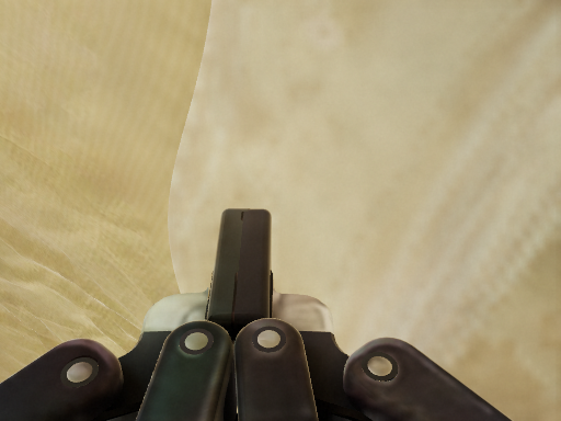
<question>Estimate how far from the lens the point at (376, 68) is.</question>
<answer>Somewhere near 15.4 cm.</answer>
<question>How far does the point at (186, 401) lie from the point of view of this shot?</question>
<answer>About 8.6 cm from the camera.</answer>
<question>What's the distance to the point at (327, 336) from the camera position?</question>
<answer>It's about 10.4 cm away.</answer>
<question>Compute the norm of the vector from the point at (186, 401) to the point at (170, 352).</question>
<answer>I'd say 1.0 cm.</answer>
<question>Compare the depth of the point at (221, 76) and the point at (468, 6); which is closer to the camera?</question>
<answer>Going with the point at (468, 6).</answer>
